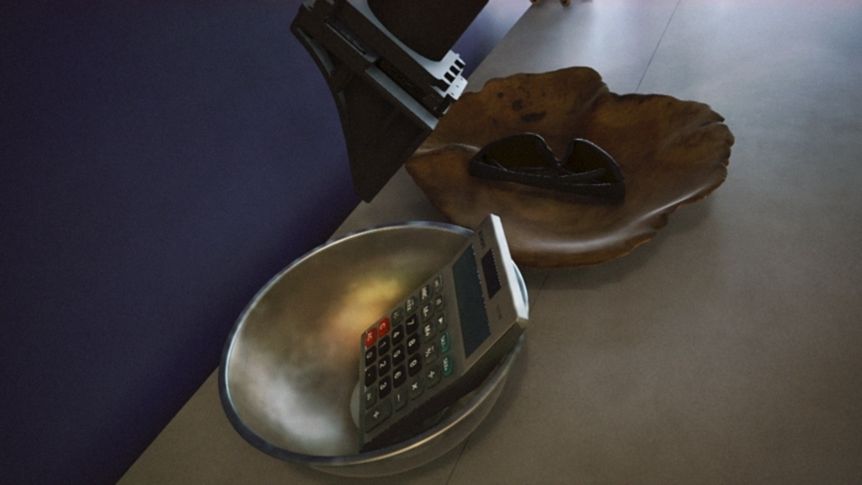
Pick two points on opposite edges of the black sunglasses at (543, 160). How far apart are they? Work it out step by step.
Physical size ≈ 12.7 cm
Endpoints: (479, 151), (622, 173)
Size in the image = √((622 - 479)² + (173 - 151)²) = 145 px
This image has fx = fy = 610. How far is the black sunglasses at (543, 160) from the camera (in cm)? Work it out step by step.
Distance from the camera = focal length × physical size / size in the image = 610 × 12.7 / 145 = 53.4 cm
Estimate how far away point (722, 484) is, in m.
0.326
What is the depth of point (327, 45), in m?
0.343
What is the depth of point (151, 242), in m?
0.448
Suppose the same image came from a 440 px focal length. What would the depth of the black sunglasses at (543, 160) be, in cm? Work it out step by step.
Distance from the camera = focal length × physical size / size in the image = 440 × 12.7 / 145 = 38.5 cm
